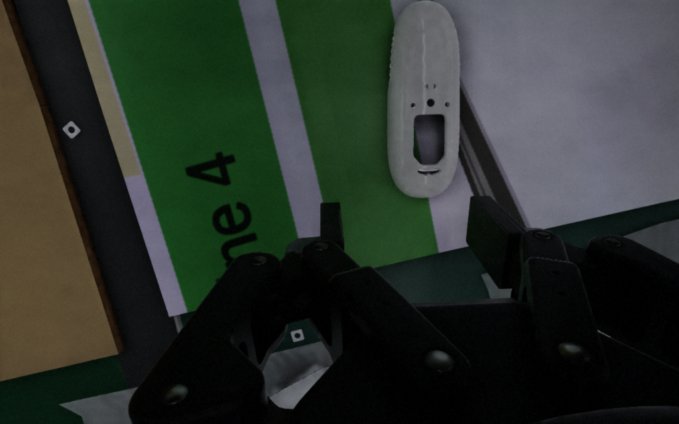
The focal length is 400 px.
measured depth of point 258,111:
8.1 in.
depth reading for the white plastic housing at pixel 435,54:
7.5 in.
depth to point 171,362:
3.2 in.
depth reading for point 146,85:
7.9 in.
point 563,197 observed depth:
8.7 in.
